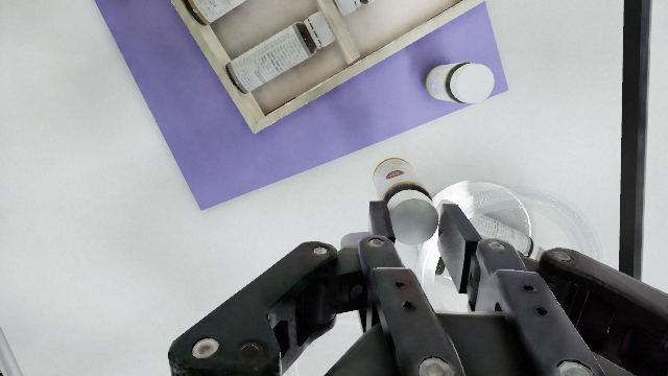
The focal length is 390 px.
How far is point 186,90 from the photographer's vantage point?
11.63 inches

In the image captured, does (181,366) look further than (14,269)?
No

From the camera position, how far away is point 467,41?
0.281 m

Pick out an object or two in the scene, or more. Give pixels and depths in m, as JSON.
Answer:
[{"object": "orange banded white vial", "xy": [397, 169], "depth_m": 0.201}, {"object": "grey banded white vial", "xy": [251, 63], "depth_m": 0.265}]

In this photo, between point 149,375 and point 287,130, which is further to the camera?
point 149,375

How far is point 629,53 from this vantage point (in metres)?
0.382

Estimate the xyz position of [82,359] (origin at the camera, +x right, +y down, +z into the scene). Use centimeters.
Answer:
(-23.9, 16.3, 36.8)

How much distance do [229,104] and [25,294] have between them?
260 mm

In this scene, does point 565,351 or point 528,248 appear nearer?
point 565,351

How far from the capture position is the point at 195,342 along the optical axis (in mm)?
83

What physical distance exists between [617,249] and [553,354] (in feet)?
1.035

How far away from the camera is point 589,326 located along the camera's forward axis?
4.59 inches

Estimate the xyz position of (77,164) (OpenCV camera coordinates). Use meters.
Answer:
(-0.209, -0.019, 0.316)

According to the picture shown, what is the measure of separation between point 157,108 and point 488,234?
0.896 ft

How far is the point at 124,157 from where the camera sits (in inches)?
12.33

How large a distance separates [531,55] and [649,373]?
0.242 metres

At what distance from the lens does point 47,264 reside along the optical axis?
342mm

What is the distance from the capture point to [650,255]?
12.72 inches
